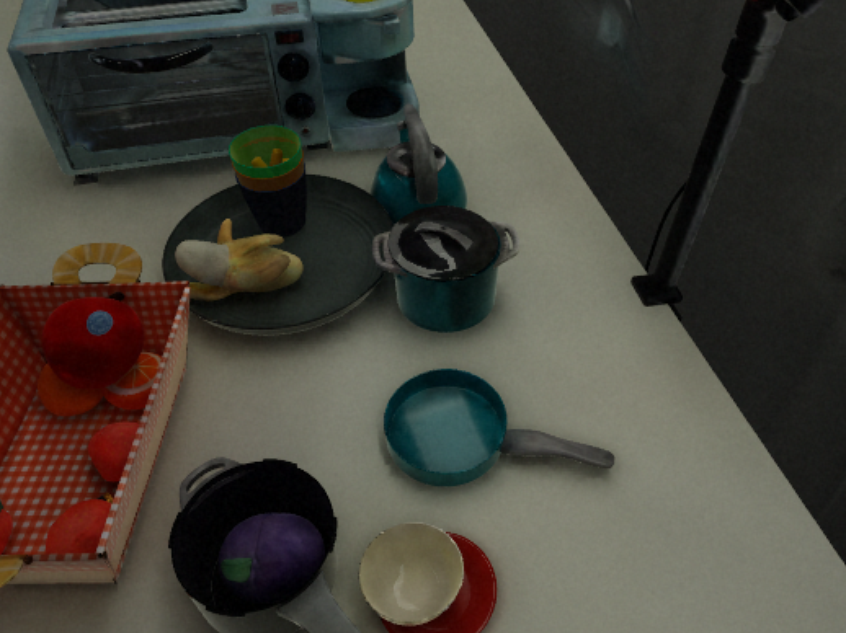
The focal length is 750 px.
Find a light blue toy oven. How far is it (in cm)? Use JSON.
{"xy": [273, 38], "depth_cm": 87.2}
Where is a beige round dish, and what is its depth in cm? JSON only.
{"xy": [400, 558], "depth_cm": 61.4}
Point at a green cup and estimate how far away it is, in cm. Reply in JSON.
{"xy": [267, 137], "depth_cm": 85.9}
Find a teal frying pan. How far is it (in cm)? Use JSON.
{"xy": [441, 431], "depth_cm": 71.3}
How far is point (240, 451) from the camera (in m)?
0.693
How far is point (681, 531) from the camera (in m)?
0.653
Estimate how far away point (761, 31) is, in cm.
62.7
